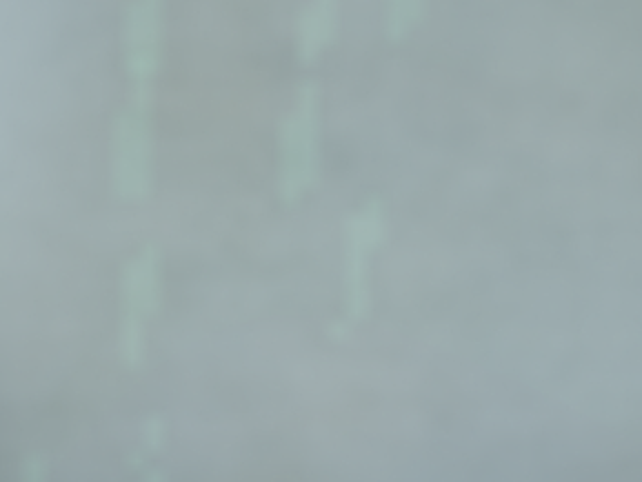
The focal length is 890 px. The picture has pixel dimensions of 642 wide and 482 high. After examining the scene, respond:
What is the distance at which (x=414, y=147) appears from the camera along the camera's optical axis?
0.530 metres

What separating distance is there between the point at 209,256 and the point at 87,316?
0.080 m

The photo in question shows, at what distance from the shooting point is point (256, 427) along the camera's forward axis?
540 mm

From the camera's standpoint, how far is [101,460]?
1.739 feet

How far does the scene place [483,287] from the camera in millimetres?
546

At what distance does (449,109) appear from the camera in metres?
0.530

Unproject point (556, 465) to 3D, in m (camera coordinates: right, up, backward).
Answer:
(0.150, -0.143, -0.568)

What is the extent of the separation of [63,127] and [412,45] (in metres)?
0.205

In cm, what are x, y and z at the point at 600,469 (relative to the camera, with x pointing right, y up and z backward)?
(18.0, -14.7, -57.2)

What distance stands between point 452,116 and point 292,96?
0.312 ft

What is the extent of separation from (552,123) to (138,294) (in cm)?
26.5

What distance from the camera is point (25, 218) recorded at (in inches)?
19.94

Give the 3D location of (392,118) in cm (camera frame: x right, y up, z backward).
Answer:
(4.1, 7.1, -52.6)

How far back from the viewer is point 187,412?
20.99 inches

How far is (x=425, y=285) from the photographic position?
0.542 meters

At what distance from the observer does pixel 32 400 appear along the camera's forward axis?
0.520 meters

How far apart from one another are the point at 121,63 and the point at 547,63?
0.248 m
